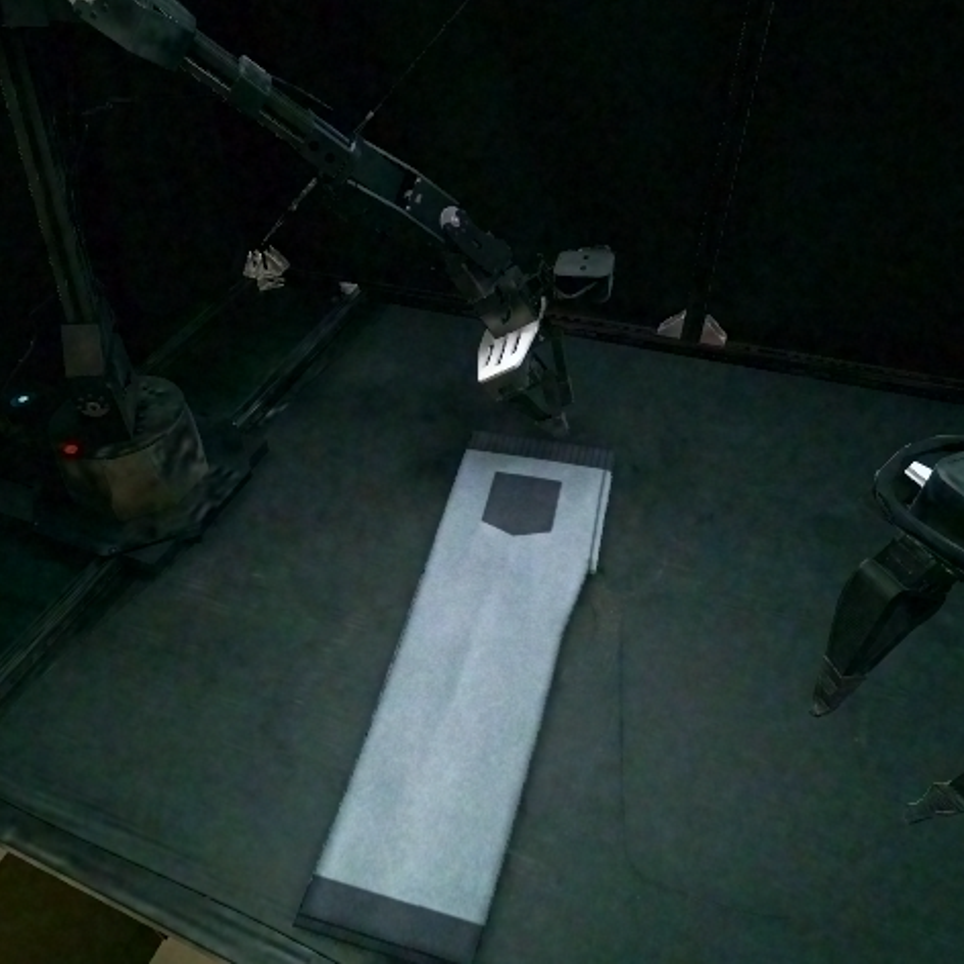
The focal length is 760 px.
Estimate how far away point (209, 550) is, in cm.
70.7
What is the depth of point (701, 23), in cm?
70.8
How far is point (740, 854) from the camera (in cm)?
49.0
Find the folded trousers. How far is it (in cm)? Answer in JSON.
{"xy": [393, 873], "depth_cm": 48.2}
